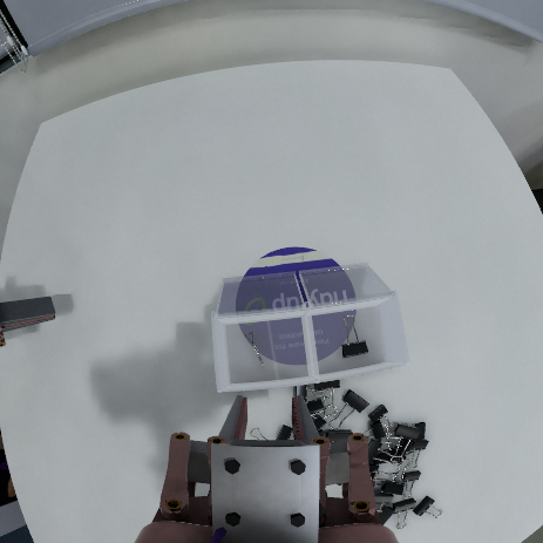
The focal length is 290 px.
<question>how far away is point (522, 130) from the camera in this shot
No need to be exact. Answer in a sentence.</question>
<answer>The distance from the camera to point (522, 130) is 65 centimetres.</answer>
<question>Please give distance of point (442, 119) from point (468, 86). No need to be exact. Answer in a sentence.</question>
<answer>The distance of point (442, 119) from point (468, 86) is about 31 centimetres.</answer>
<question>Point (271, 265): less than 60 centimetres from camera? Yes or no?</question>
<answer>Yes</answer>
